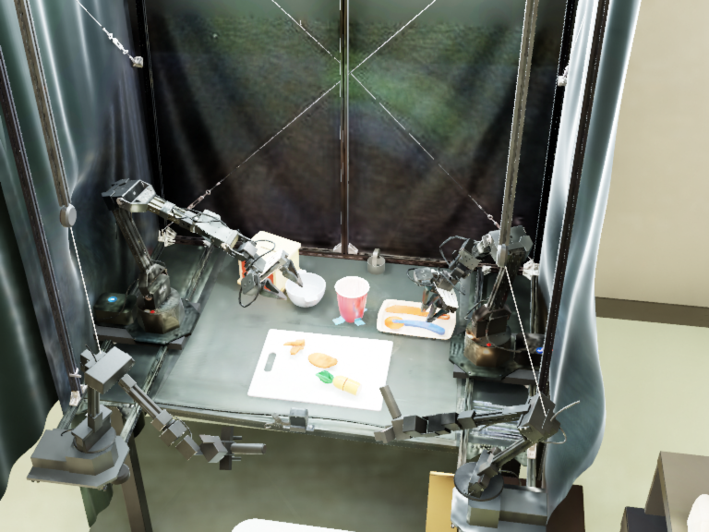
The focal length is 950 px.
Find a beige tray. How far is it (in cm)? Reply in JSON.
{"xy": [442, 323], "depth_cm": 279.4}
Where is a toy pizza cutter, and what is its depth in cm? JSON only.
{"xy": [393, 322], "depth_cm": 278.4}
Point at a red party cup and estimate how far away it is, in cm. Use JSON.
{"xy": [352, 307], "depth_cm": 275.2}
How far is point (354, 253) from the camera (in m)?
3.04
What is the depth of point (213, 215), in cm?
249.3
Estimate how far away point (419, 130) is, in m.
2.76
